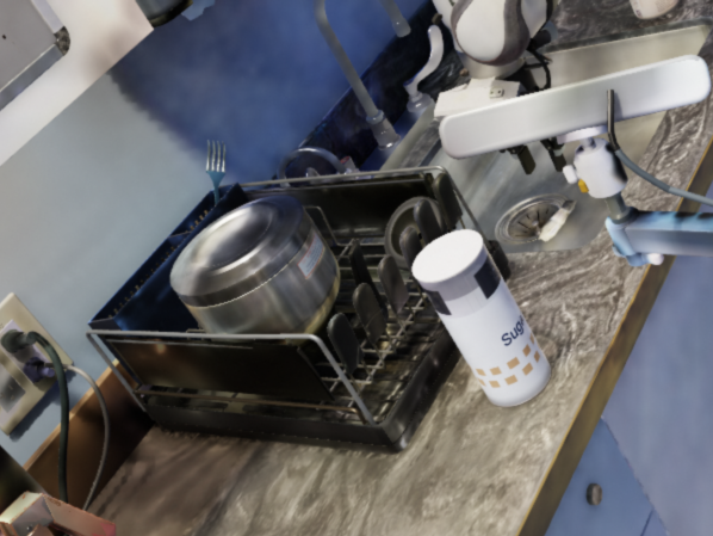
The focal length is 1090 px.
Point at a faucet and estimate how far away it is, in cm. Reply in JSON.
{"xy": [419, 112], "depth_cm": 173.4}
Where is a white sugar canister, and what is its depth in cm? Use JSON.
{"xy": [451, 266], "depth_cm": 103.5}
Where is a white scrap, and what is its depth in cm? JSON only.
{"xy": [558, 221], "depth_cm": 162.7}
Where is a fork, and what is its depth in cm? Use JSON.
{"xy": [216, 176], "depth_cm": 144.0}
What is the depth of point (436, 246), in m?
1.07
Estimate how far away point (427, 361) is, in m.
1.18
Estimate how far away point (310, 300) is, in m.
1.16
